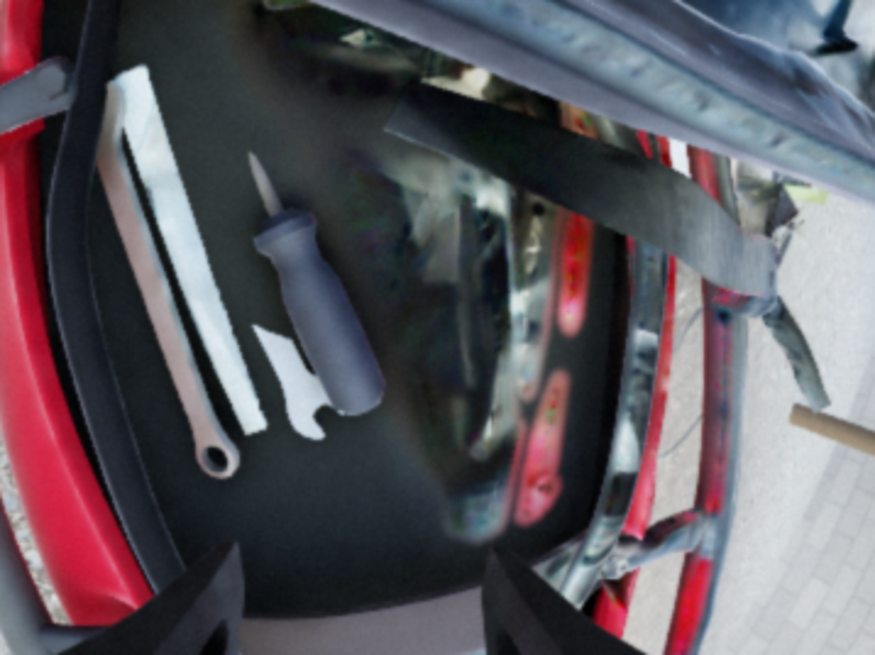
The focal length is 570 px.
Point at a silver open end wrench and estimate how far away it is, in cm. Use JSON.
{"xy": [299, 387], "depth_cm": 19.8}
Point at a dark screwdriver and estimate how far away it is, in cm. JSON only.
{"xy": [340, 350], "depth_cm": 18.1}
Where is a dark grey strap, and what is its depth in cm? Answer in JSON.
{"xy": [519, 138], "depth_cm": 14.3}
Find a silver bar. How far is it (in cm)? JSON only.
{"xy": [147, 157], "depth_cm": 17.5}
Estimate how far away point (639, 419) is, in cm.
18.3
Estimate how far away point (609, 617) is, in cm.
19.4
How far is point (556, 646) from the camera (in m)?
0.061
